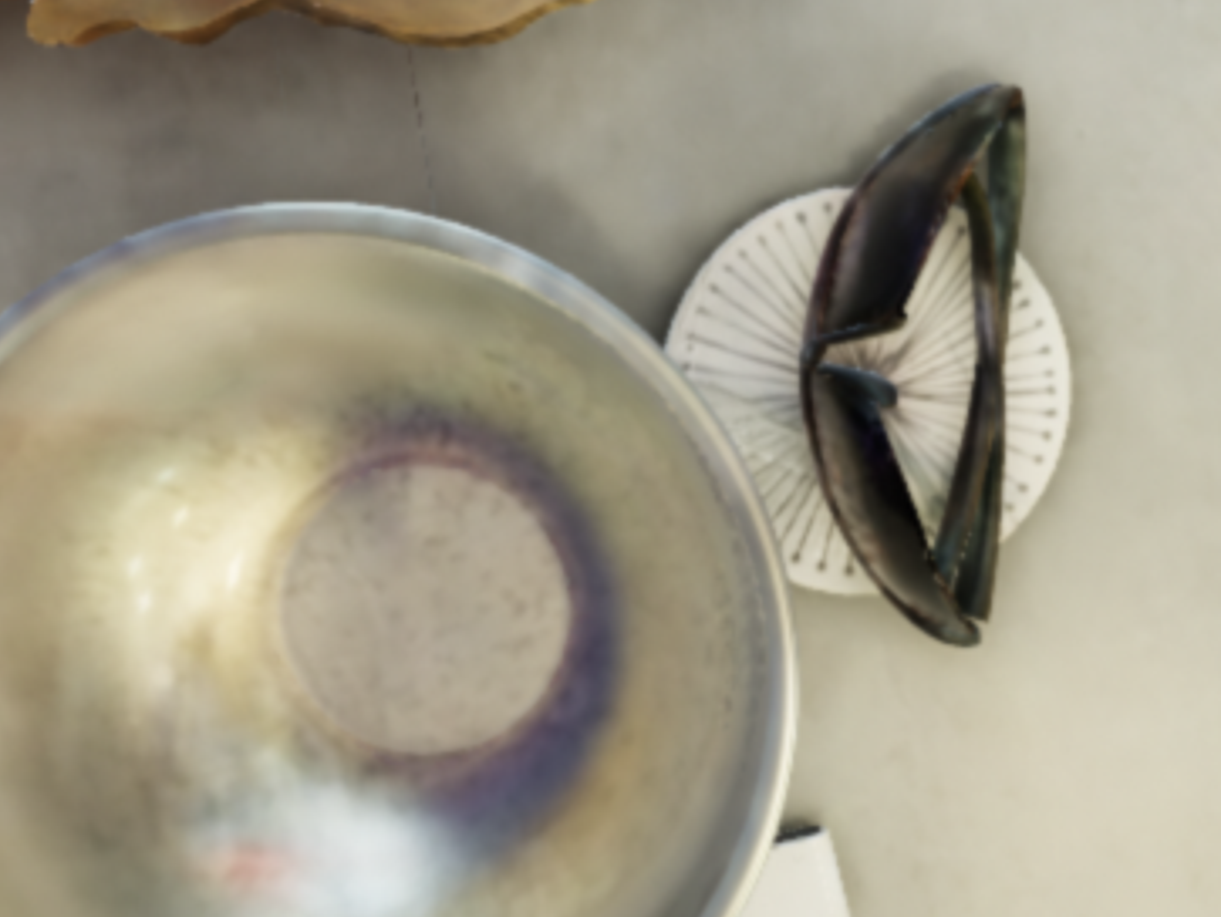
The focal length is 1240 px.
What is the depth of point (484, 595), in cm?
32.5
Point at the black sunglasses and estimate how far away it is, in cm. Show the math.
Location: (892, 541)
Edges: (889, 599), (922, 118)
Span in the image = √((922 - 889)² + (599 - 118)²) = 482 px
Actual span ≈ 11.8 cm
Distance from the camera = focal length × actual span / span in the image = 1240 × 11.8 / 482 = 30.4 cm
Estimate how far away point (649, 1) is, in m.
0.318
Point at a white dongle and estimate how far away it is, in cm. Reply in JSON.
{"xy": [774, 905], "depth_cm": 32.1}
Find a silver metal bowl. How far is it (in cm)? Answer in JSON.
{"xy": [298, 527], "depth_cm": 32.4}
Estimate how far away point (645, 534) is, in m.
0.312
